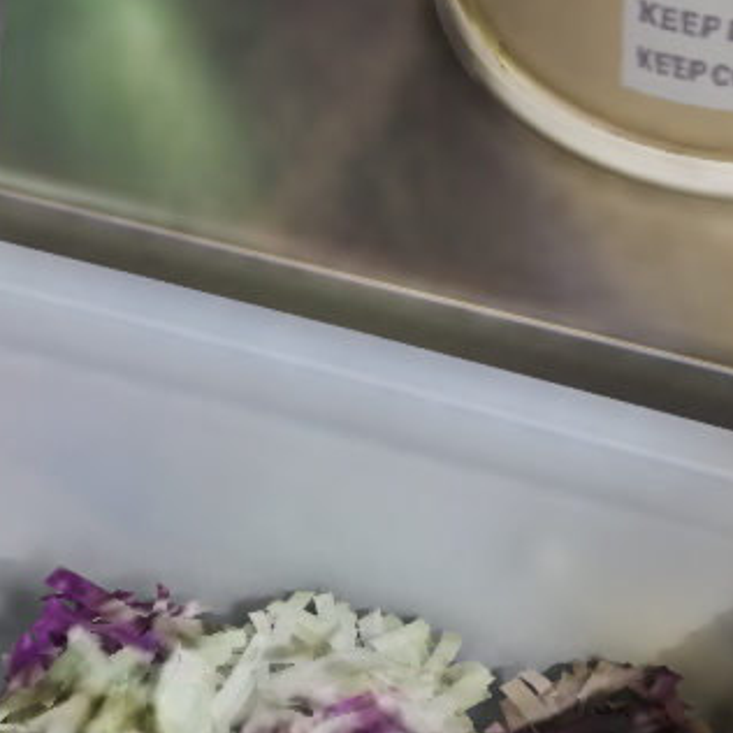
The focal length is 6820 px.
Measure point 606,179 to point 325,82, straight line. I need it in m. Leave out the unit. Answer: 0.07
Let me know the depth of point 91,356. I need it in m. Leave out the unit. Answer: 1.67
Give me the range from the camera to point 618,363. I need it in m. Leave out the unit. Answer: 1.65
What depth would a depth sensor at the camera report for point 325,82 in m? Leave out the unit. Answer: 1.69
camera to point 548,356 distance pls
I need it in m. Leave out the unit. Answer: 1.66
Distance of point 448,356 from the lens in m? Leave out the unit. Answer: 1.66
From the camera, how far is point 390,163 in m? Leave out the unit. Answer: 1.68
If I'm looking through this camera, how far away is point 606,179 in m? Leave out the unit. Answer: 1.68
